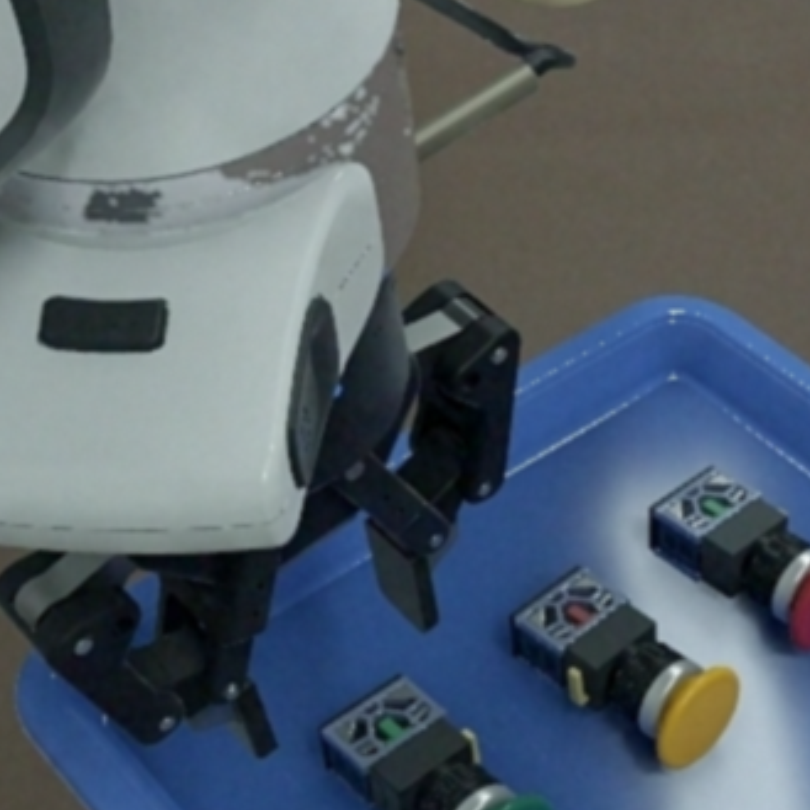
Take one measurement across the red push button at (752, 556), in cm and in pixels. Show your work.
Physical span ~ 3.8 cm
Edges: (726, 598), (782, 511)
Span in pixels = sqrt((782 - 726)**2 + (598 - 511)**2) = 103 px
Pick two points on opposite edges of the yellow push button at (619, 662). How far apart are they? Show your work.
Physical span ~ 8.2 cm
Edges: (529, 600), (720, 733)
Span in pixels = sqrt((720 - 529)**2 + (733 - 600)**2) = 233 px
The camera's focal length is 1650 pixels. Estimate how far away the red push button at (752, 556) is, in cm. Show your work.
Depth = focal length * physical span / span in pixels = 1650 * 3.8 / 103 = 60.9 cm
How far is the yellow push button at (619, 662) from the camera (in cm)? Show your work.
Depth = focal length * physical span / span in pixels = 1650 * 8.2 / 233 = 58.1 cm
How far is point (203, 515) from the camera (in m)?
0.267
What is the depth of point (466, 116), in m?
0.363
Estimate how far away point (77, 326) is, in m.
0.272
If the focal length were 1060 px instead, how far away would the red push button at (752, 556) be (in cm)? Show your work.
Depth = focal length * physical span / span in pixels = 1060 * 3.8 / 103 = 39.1 cm
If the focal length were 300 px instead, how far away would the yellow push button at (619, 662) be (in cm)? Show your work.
Depth = focal length * physical span / span in pixels = 300 * 8.2 / 233 = 10.6 cm
